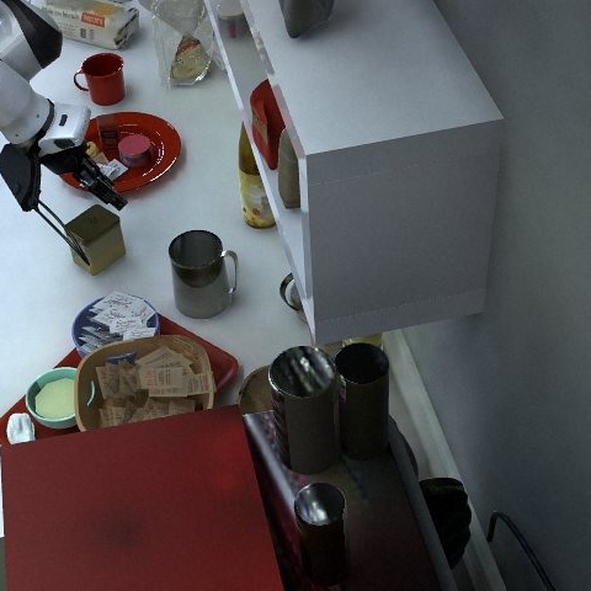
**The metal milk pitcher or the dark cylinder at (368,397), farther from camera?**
metal milk pitcher

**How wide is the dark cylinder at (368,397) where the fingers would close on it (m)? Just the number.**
0.05

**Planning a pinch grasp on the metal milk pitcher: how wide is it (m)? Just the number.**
0.11

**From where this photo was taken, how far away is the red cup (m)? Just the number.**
2.35

